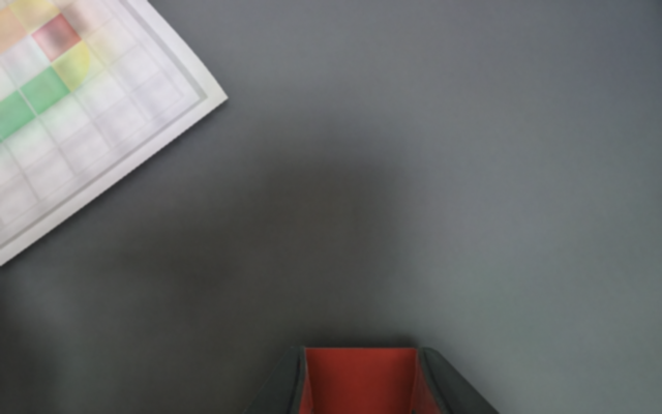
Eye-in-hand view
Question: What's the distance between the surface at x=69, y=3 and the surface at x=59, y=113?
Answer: 2.8 cm

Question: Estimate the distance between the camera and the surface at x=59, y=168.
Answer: 11.8 cm

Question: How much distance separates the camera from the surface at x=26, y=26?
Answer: 12.5 cm

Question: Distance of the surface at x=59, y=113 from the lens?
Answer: 12.1 cm

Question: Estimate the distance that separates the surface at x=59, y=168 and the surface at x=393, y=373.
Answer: 8.8 cm

